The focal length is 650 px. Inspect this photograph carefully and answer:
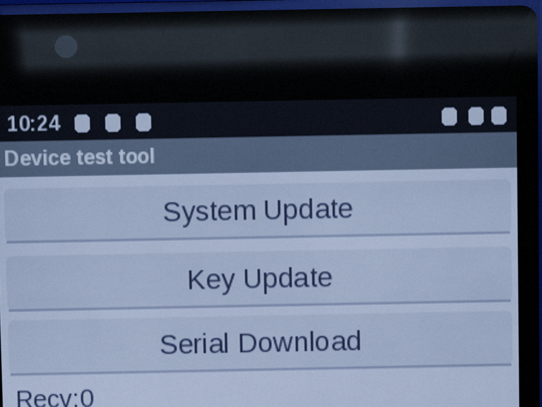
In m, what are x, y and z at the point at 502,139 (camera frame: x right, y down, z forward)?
(0.030, -0.008, 0.086)

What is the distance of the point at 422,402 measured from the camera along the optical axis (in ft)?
0.28

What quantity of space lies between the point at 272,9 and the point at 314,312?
0.131 feet

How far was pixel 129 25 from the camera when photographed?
0.279 ft

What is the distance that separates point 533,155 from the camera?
8.6 centimetres

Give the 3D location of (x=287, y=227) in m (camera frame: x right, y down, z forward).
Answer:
(0.002, 0.003, 0.086)

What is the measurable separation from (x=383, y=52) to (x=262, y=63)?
0.02 metres

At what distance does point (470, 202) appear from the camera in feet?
0.28

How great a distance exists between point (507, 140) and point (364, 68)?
2.1 cm

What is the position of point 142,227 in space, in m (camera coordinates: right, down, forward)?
(-0.017, 0.003, 0.086)

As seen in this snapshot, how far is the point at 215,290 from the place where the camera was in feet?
0.28

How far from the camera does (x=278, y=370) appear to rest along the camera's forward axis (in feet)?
0.28

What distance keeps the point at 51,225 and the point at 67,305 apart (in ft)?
0.04

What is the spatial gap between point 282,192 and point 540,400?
0.04m

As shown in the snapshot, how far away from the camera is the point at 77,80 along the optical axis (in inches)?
3.35

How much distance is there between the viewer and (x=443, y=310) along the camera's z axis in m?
0.09

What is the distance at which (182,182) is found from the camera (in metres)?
0.09
